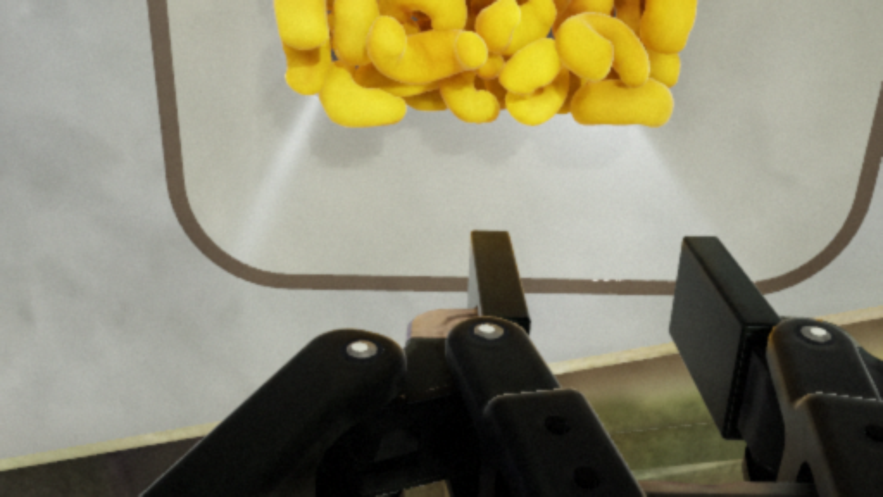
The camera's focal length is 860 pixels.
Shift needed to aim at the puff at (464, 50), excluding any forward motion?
left 0.9 in and up 0.8 in
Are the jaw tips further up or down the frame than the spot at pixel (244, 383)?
up
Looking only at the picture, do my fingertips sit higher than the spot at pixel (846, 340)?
yes
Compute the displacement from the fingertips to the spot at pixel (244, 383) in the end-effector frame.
left 4.7 in, down 5.5 in and forward 7.0 in
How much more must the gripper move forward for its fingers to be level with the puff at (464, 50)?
around 4.9 in
